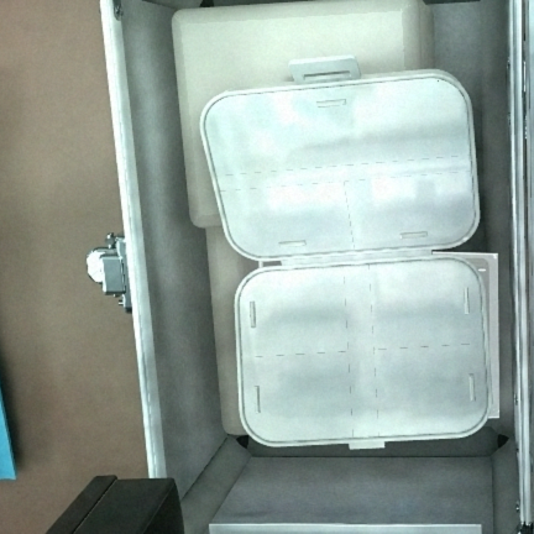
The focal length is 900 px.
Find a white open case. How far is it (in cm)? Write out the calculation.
Location: (323, 150)
Edge pixels: (330, 57), (367, 448)
Size in pixels = sqrt((367 - 330)^2 + (448 - 57)^2) = 393 px
Actual size ≈ 16.1 cm
Depth = focal length * actual size / size in pixels = 900 * 16.1 / 393 = 36.9 cm
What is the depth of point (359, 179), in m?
0.37
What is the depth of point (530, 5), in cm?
31.8
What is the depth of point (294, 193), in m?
0.37
